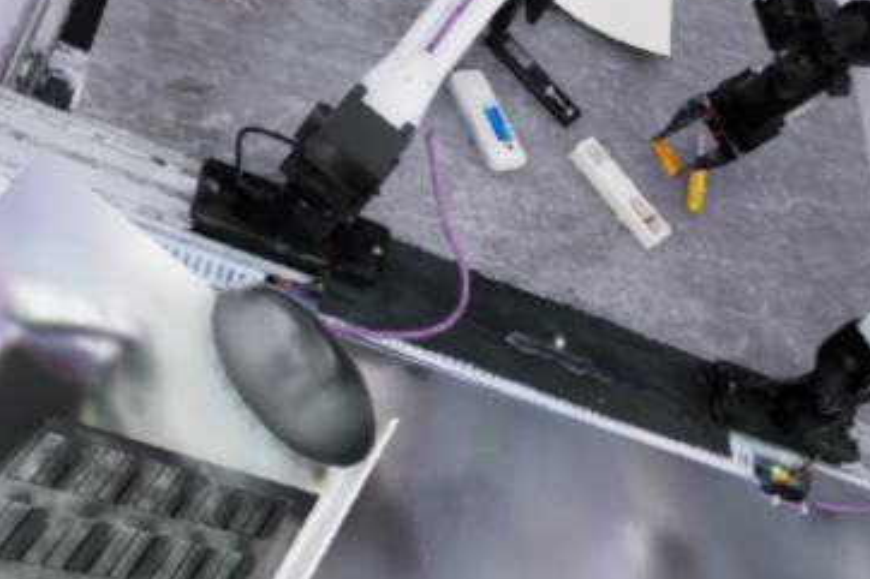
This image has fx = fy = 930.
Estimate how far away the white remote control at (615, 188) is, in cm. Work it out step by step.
Actual size: about 15.0 cm
Edge pixels: (579, 144), (660, 242)
Size in the image = sqrt((660 - 579)^2 + (242 - 144)^2) = 127 px
Distance = focal length * actual size / size in the image = 930 * 15.0 / 127 = 109.8 cm
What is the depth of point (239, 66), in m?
0.982
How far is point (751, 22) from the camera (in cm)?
142.7
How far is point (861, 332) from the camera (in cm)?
93.3
